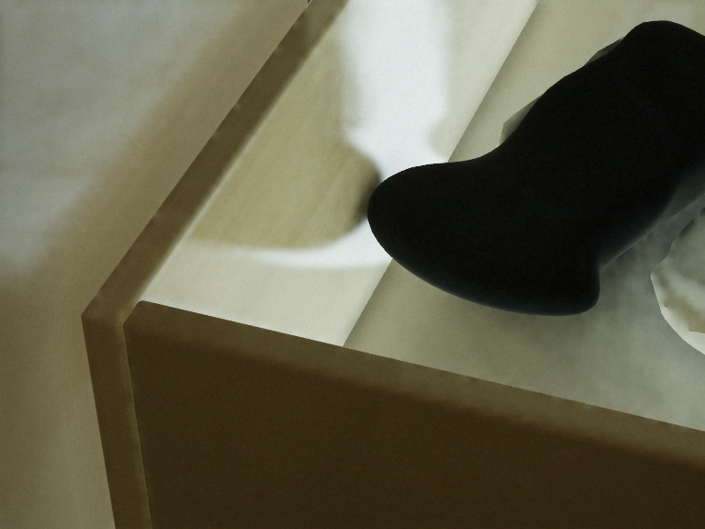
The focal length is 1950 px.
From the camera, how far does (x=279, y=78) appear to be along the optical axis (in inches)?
24.01

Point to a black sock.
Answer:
[648, 138]

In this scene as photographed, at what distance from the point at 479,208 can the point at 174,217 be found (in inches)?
6.94

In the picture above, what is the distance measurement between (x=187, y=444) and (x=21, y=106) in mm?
110

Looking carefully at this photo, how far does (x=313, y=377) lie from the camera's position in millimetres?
507

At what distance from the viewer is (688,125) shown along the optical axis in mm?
744

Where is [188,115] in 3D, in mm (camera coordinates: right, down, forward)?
(-50, -46, 595)

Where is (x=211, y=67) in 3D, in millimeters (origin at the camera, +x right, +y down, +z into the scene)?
(-44, -61, 605)

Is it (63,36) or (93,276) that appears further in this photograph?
(93,276)

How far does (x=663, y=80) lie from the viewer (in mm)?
765

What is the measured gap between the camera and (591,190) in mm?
718

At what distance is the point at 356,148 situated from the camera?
2.254 ft

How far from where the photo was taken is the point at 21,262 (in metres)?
0.508

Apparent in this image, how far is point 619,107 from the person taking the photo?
0.750 metres

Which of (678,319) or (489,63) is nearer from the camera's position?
(678,319)

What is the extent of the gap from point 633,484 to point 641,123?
0.917 ft

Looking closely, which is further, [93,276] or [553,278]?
[553,278]

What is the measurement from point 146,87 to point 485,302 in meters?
0.169
